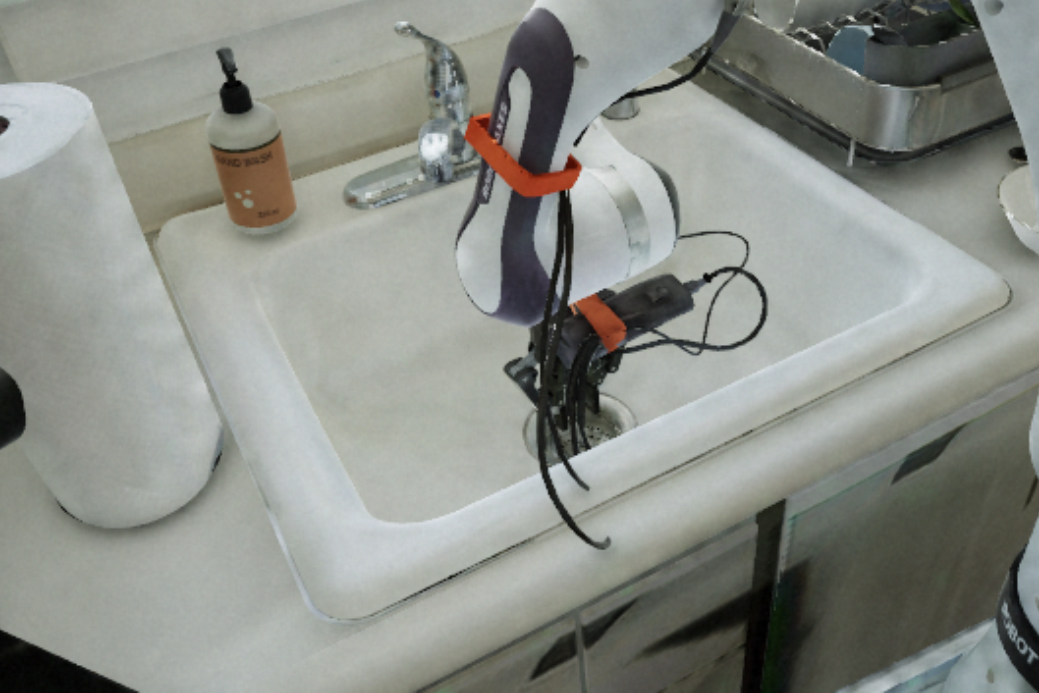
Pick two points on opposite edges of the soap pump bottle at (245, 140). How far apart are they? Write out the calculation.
Actual size ≈ 18.0 cm
Opposite edges: (221, 47), (270, 232)
Apparent size = √((270 - 221)² + (232 - 47)²) = 191 px
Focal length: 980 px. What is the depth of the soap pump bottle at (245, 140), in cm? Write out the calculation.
Depth = focal length · actual size / apparent size = 980 · 18.0 / 191 = 92.4 cm
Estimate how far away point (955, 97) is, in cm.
90.8
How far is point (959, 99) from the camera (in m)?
0.912
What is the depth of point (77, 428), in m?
0.644
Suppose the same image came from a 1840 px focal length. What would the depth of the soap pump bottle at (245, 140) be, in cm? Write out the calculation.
Depth = focal length · actual size / apparent size = 1840 · 18.0 / 191 = 173.4 cm
